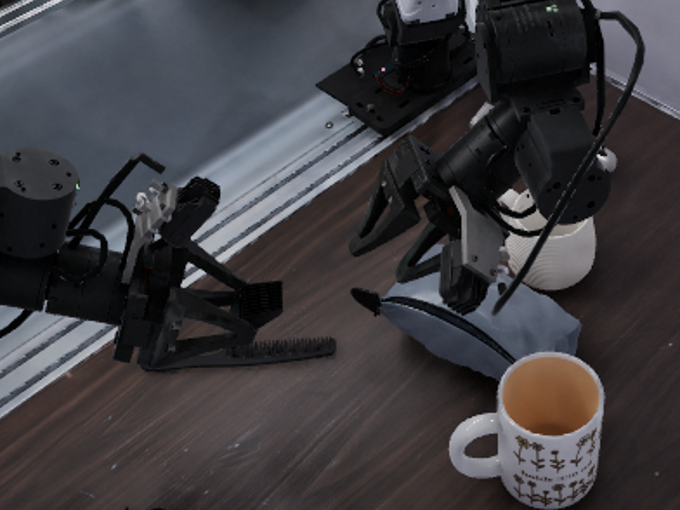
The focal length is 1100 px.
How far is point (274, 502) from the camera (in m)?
0.95
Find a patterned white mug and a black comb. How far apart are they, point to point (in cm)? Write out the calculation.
Patterned white mug: at (552, 458), depth: about 88.4 cm
Black comb: at (219, 359), depth: about 105.6 cm
Gap across the image: about 31.6 cm
Depth gap = 105.6 - 88.4 = 17.2 cm
Distance = sqrt(gap across the image^2 + depth gap^2) = sqrt(31.6^2 + 17.2^2) = 36.0 cm
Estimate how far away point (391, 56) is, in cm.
137.4
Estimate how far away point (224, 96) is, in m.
1.33
